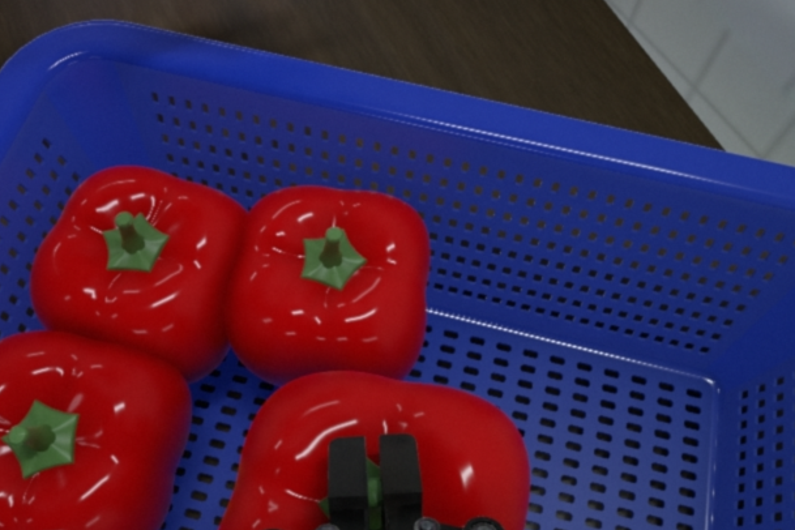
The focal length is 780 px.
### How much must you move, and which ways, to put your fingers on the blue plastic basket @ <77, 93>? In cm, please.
Left by 11 cm; up by 4 cm; forward by 17 cm

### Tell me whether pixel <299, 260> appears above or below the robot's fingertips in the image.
Above

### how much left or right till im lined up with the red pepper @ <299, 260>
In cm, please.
Left by 2 cm

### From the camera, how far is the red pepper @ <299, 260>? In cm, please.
27 cm

